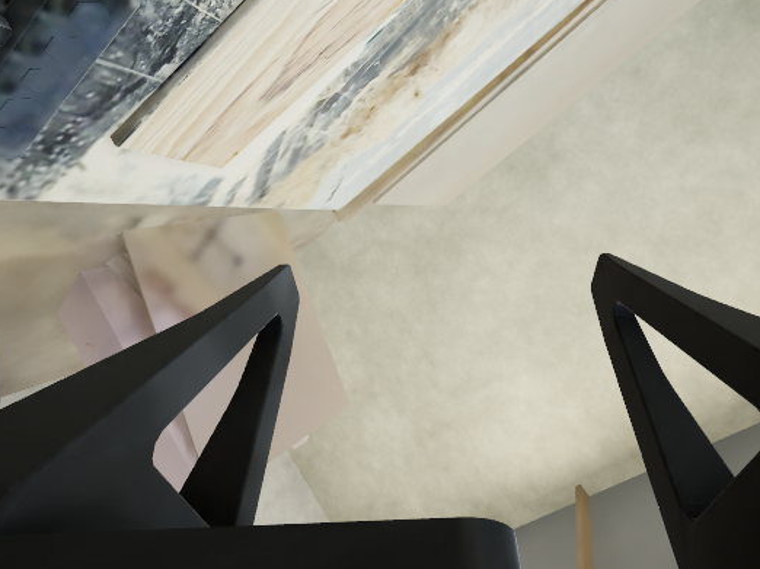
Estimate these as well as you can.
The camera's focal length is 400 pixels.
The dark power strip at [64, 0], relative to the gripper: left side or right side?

left

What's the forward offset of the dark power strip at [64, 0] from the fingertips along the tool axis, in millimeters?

314

